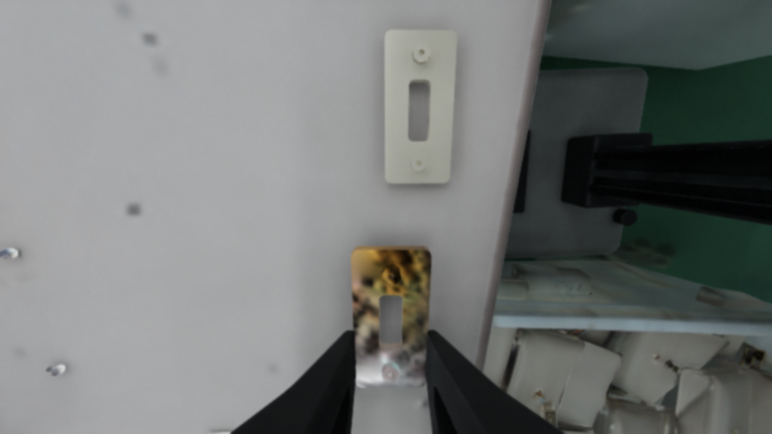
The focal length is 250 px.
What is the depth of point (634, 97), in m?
0.594
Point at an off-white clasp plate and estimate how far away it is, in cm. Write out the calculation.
Pixel: (422, 160)
Edge pixels: (385, 106), (453, 106)
Span in the image = 453 - 385 = 68 px
Real span ~ 2.2 cm
Distance from the camera = focal length * real span / span in the image = 250 * 2.2 / 68 = 8.1 cm
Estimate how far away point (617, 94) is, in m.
0.591
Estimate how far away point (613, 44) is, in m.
0.631
